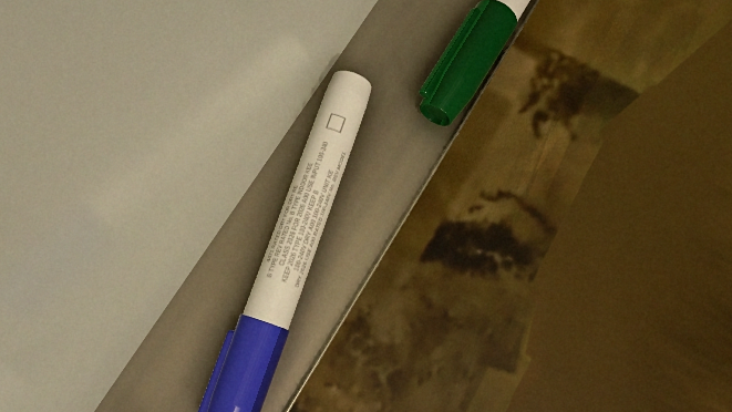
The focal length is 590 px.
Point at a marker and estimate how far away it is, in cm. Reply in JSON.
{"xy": [313, 174], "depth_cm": 20.8}
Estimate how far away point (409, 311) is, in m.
1.02
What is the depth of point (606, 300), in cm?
103.8
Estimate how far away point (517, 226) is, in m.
1.07
